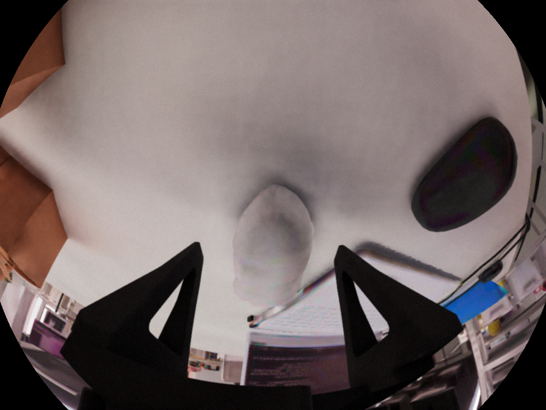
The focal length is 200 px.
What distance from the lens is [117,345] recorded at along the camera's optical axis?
3.3cm

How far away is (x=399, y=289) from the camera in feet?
0.197

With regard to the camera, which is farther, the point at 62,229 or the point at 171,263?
the point at 62,229

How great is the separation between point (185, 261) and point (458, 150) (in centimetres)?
16.5

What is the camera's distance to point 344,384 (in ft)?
0.906

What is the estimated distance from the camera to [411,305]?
50 millimetres

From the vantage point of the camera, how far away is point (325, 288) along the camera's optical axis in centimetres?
17.5

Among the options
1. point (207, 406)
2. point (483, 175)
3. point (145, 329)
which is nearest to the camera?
point (207, 406)

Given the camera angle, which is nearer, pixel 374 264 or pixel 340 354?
pixel 374 264

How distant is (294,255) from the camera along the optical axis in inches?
4.23

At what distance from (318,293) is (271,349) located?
0.180m

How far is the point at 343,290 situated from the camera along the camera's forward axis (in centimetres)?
9.5

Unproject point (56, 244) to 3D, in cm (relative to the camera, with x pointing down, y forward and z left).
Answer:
(4.7, 13.4, 26.0)

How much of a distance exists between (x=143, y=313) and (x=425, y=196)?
0.153 meters

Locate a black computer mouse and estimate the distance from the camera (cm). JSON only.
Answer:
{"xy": [462, 179], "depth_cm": 7.9}

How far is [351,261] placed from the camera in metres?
0.090

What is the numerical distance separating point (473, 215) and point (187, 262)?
0.592 ft

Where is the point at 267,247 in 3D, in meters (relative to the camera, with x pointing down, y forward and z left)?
(0.022, 0.102, 0.003)
